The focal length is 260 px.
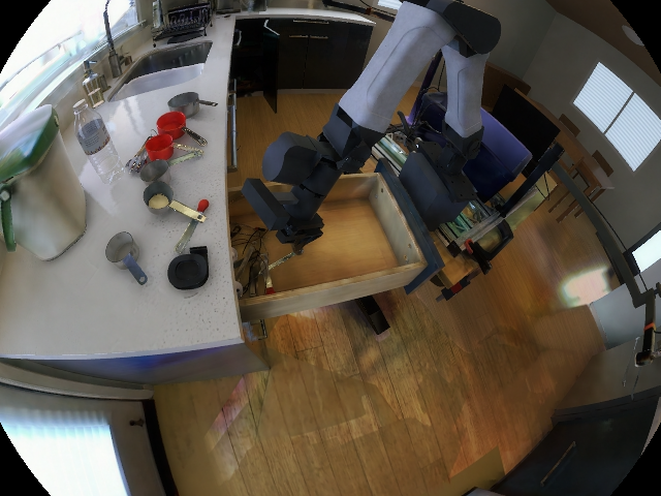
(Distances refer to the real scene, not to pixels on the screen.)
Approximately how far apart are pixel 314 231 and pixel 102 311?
0.393 m

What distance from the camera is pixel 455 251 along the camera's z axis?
24.98 inches

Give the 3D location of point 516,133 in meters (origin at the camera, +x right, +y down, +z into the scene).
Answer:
(0.909, -0.557, 0.939)

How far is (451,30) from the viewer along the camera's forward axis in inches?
8.13

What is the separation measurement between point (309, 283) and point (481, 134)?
0.481 metres

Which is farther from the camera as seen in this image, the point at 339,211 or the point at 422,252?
the point at 339,211

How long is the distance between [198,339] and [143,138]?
521 mm

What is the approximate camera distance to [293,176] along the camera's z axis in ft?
1.108

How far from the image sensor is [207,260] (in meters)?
0.354

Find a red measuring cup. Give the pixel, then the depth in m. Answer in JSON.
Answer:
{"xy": [171, 122], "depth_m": 0.498}

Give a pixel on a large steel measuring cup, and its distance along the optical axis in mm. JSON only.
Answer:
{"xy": [178, 101], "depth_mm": 538}

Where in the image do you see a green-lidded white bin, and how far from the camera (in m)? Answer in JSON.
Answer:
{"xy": [51, 184], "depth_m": 0.218}

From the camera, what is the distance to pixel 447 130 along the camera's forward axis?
464mm

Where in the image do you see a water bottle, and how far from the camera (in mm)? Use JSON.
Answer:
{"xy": [98, 153], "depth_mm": 322}

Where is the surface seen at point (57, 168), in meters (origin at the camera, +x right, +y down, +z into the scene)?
(-0.450, -0.130, 0.236)

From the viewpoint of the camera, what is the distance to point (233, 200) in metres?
0.542

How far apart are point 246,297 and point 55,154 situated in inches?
18.28

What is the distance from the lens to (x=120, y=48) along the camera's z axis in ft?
2.363

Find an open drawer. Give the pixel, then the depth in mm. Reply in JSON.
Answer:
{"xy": [357, 233], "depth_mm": 619}

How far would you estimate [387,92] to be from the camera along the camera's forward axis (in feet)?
0.916

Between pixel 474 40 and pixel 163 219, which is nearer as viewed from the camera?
pixel 474 40

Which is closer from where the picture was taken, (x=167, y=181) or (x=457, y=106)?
(x=457, y=106)

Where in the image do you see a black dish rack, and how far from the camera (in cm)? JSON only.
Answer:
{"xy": [180, 18], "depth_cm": 101.4}
